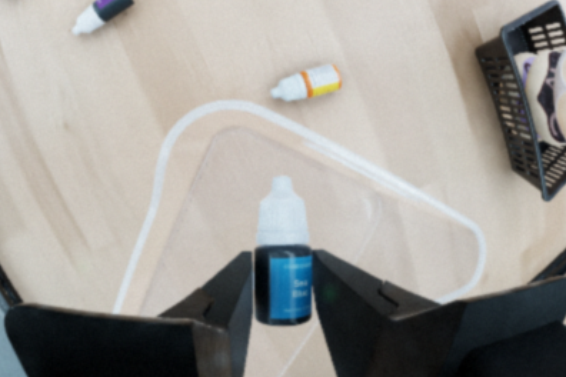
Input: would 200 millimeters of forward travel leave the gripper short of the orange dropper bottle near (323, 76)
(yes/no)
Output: No.
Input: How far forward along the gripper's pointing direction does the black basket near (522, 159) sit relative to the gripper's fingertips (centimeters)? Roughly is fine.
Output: Estimated 12 centimeters.
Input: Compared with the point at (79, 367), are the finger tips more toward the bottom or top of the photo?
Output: The finger tips are closer to the top edge than the point at (79, 367).
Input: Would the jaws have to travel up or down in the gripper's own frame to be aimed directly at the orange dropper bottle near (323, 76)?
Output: Move up.
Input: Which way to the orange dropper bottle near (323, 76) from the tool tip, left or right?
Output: Right, no doubt.
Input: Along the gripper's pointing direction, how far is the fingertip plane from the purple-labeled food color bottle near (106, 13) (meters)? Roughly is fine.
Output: Looks like 0.11 meters.
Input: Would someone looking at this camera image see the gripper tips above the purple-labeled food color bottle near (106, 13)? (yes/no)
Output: No.
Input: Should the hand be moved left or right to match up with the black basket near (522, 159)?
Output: Right.
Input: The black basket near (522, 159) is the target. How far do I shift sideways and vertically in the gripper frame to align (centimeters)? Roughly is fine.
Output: You'd move 23 centimeters right and 2 centimeters up.
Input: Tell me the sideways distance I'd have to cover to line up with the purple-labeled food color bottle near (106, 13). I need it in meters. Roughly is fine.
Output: It's 0.11 meters left.
